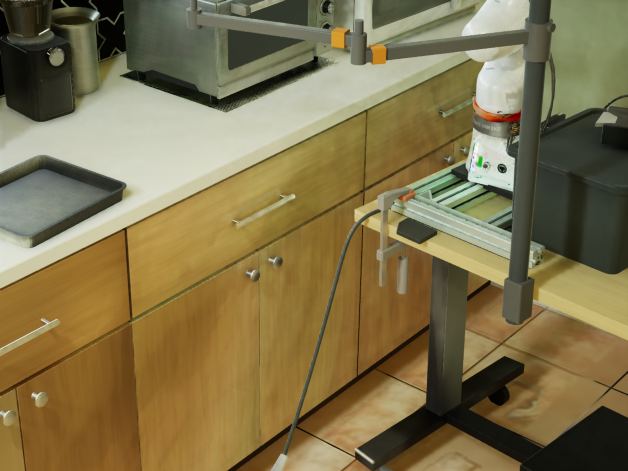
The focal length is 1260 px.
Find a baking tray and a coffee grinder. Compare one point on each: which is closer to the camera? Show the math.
Baking tray: pixel (40, 196), depth ≈ 250.9 cm
Coffee grinder: pixel (41, 80), depth ≈ 278.5 cm
Depths: 250.9 < 278.5
Answer: baking tray
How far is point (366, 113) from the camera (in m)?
3.029
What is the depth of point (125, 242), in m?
2.498
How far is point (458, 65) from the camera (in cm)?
329.9
